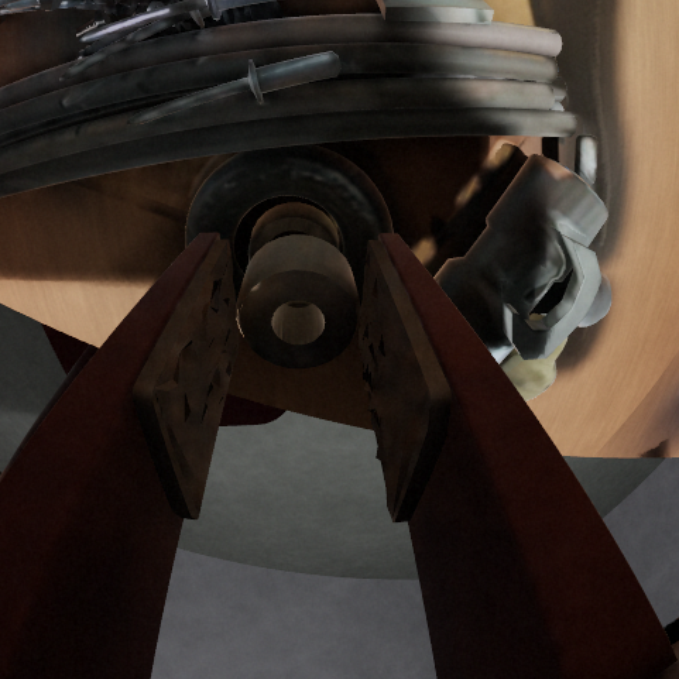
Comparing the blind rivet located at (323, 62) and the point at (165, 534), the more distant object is the blind rivet located at (323, 62).
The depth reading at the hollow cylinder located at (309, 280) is sixty-two millimetres.
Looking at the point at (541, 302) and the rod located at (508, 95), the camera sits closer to the rod located at (508, 95).
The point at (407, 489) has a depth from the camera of thirty-nine millimetres.
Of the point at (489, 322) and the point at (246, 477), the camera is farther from the point at (246, 477).
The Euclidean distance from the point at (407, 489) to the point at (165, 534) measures twenty-six millimetres.
